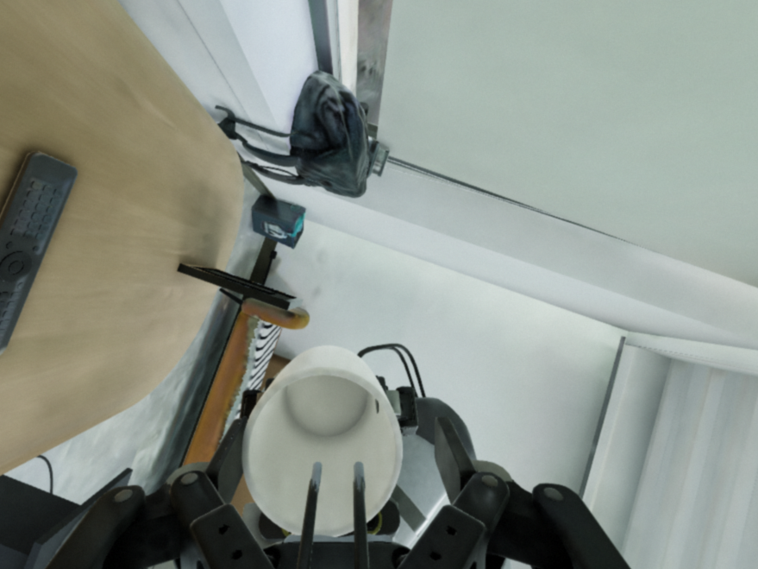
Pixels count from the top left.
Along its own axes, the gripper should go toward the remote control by 28.1 centimetres left and 6.9 centimetres up.
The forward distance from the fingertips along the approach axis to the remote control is 13.4 centimetres.
